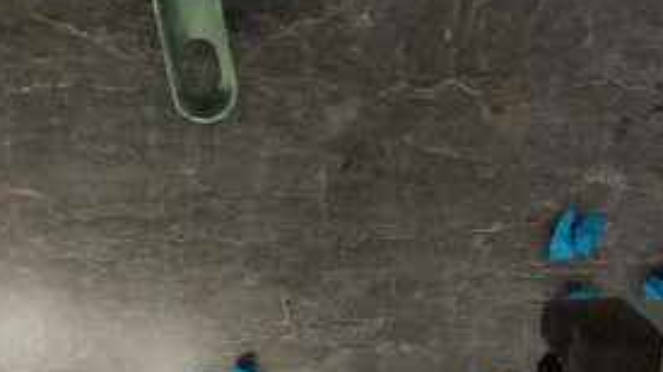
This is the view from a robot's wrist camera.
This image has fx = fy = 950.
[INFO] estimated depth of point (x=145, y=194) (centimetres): 43.1
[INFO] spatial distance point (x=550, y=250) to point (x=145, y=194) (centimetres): 19.0
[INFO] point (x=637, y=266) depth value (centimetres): 47.5
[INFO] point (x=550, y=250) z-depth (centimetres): 45.6
